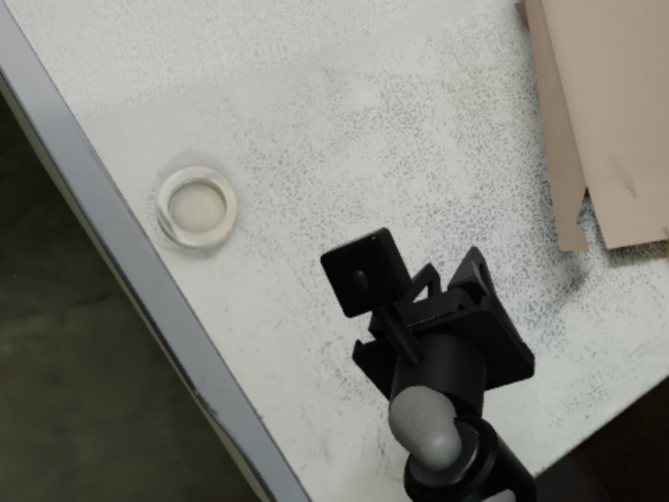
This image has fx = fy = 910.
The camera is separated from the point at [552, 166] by 71.7 cm.
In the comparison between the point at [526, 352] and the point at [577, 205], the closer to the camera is the point at [526, 352].
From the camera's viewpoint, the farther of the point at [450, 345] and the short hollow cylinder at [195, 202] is the short hollow cylinder at [195, 202].
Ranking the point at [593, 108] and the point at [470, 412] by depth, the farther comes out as the point at [593, 108].
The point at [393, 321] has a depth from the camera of 53.5 cm.
